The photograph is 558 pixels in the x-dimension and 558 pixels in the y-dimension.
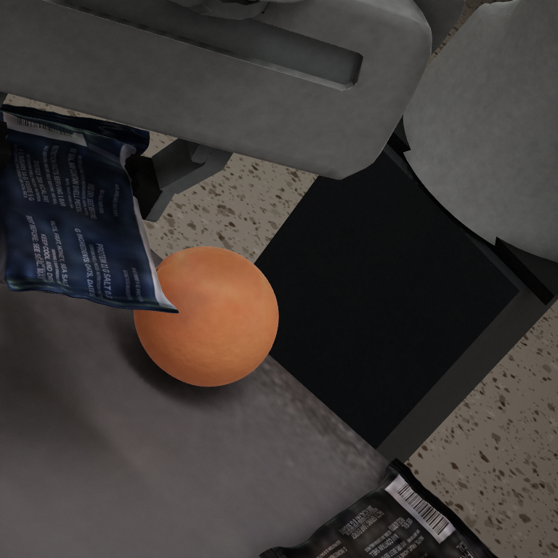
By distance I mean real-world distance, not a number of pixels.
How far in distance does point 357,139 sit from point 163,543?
16.4 cm

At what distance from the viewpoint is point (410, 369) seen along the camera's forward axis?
2.752ft

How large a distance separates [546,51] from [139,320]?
1.053 feet

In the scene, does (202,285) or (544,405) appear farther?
(544,405)

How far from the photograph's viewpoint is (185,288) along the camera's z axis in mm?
541

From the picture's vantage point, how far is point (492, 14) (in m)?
0.81

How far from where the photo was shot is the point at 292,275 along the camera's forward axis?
2.867ft

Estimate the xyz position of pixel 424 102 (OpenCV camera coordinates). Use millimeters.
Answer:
(88, -106, 826)

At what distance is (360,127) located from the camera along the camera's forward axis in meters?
0.49

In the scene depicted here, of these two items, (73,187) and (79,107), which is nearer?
(79,107)

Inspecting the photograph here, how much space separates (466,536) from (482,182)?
26.4cm

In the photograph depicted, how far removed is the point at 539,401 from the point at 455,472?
332 millimetres

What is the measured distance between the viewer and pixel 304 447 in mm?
586

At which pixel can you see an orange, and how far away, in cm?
[240, 304], 54.3 cm

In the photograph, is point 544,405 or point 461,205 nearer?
point 461,205

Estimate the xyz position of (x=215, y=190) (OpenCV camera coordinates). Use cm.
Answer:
(-10.6, -14.7, 229.2)

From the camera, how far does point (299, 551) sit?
52.2cm

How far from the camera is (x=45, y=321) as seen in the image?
21.89 inches
